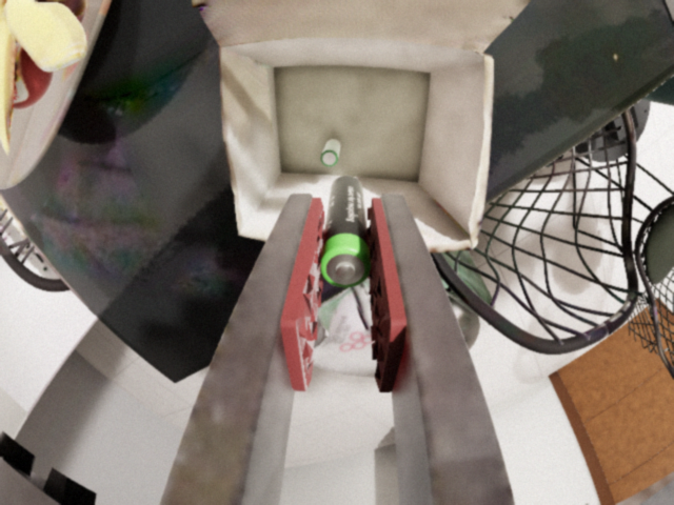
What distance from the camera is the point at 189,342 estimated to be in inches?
12.95

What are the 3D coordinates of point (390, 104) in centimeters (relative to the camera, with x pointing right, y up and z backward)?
(3.7, 10.3, -19.5)

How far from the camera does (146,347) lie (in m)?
0.344

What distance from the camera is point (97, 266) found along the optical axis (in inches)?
11.06

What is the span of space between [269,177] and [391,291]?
16.1 cm

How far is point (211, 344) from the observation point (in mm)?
327

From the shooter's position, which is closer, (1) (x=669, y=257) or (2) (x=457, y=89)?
(2) (x=457, y=89)

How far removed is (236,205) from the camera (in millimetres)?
125

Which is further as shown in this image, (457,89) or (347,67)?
(347,67)

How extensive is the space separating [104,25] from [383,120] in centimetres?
25.7

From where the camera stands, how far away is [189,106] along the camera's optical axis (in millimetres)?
199

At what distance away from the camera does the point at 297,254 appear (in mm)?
49

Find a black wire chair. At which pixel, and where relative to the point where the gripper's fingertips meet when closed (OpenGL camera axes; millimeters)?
(631, 278), offset (424, -43, -222)

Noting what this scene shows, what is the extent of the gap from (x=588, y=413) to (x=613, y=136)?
149.3 centimetres

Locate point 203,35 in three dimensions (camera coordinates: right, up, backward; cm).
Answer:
(-9.8, 16.0, -17.1)

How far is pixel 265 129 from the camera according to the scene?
0.173m

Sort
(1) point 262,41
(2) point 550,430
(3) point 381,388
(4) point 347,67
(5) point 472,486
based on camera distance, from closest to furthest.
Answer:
(5) point 472,486 → (3) point 381,388 → (1) point 262,41 → (4) point 347,67 → (2) point 550,430

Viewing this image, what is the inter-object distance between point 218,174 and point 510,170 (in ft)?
0.769
